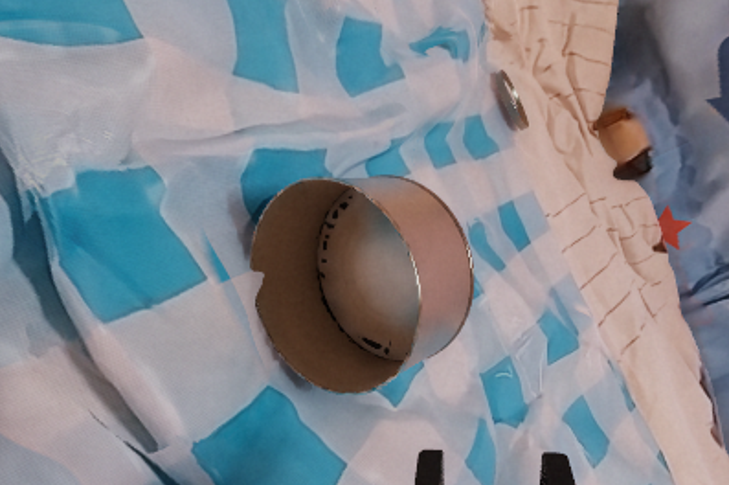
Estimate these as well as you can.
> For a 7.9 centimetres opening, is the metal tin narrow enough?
No
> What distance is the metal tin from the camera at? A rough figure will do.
Roughly 28 centimetres
